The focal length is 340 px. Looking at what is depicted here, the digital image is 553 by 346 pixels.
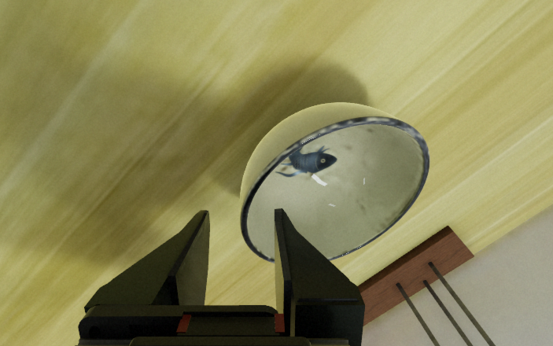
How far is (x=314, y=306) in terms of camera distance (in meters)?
0.106

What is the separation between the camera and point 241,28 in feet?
0.574

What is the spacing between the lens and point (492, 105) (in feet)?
0.904

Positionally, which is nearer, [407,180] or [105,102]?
[105,102]

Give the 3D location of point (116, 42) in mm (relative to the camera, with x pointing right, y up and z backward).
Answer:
(-77, 62, -160)

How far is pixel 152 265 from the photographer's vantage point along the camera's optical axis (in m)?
0.127

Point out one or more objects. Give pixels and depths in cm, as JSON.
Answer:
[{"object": "white bowl", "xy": [355, 181], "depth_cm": 24.3}, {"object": "rack", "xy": [423, 260], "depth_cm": 40.3}]

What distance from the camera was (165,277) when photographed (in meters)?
0.119

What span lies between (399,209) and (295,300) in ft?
0.455

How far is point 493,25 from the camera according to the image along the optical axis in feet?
0.736

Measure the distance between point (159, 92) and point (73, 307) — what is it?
0.697ft

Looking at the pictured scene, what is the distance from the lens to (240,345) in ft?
0.291

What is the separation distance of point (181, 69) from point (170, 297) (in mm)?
116

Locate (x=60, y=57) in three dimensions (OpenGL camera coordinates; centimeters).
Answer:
(-10.2, 5.5, -15.7)

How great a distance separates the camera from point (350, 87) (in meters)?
0.221

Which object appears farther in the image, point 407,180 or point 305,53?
point 407,180

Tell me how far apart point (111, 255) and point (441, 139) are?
27.9 cm

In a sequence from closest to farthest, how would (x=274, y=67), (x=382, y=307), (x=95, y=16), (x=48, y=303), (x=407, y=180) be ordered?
1. (x=95, y=16)
2. (x=274, y=67)
3. (x=407, y=180)
4. (x=48, y=303)
5. (x=382, y=307)
